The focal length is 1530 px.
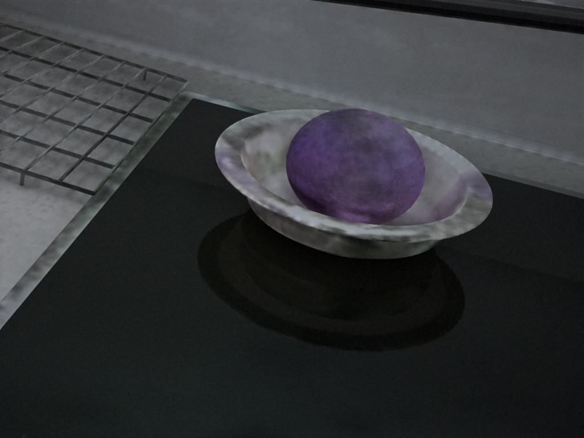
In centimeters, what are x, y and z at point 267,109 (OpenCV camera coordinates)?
(-1.6, -7.5, 103.7)

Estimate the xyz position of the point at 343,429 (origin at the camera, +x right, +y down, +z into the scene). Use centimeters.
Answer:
(2.4, 9.8, 71.0)

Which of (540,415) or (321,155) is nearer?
(540,415)

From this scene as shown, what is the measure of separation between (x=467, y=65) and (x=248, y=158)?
22.2 cm

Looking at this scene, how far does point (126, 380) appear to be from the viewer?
0.714 metres

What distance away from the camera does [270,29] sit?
1063 mm

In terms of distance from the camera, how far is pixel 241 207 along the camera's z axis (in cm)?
89.0

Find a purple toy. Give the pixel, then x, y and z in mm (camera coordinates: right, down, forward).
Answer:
(385, 182), at (52, -20, 848)

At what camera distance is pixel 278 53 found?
1069mm

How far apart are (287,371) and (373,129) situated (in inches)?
6.91

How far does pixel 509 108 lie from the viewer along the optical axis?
1.048 m

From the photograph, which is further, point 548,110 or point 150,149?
point 548,110

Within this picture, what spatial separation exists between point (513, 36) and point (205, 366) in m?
0.397

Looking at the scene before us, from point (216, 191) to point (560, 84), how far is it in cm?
27.1

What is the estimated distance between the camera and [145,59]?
107.6 cm

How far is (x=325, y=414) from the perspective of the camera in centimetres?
71.8

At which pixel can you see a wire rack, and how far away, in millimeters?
(33, 142), 906 millimeters

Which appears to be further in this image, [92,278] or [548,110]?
[548,110]

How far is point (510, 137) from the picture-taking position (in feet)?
3.464
